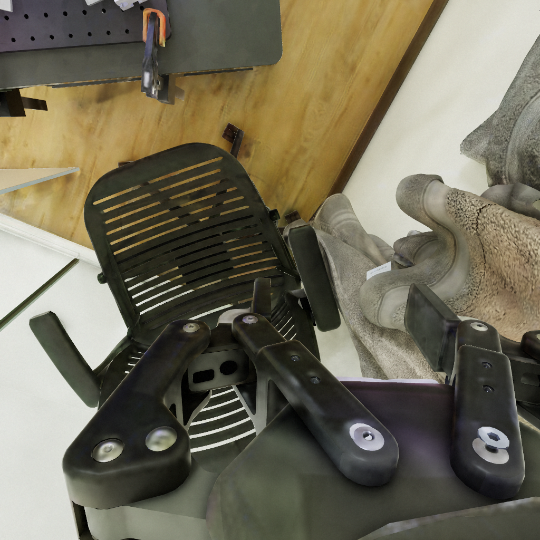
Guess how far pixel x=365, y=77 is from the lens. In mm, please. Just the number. 1241
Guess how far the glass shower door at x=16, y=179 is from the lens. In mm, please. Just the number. 1005
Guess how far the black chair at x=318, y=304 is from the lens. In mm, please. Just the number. 731
